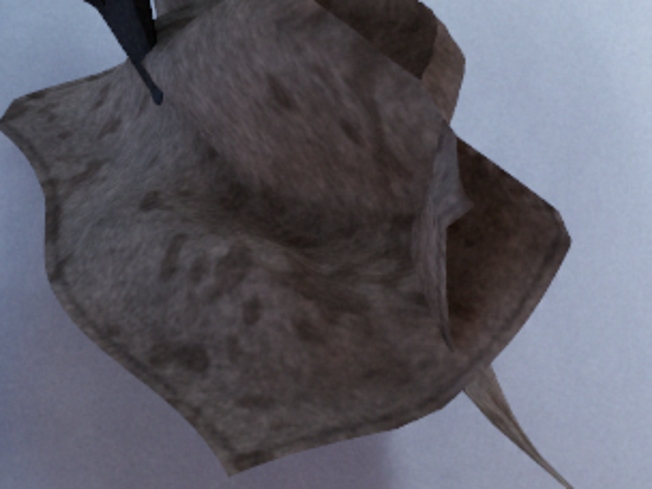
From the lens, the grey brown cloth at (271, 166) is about 358 mm away.
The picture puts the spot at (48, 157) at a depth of 440 mm.
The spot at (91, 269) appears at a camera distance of 375 mm.
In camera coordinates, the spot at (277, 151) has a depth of 355 mm.
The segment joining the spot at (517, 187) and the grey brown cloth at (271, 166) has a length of 68 mm.
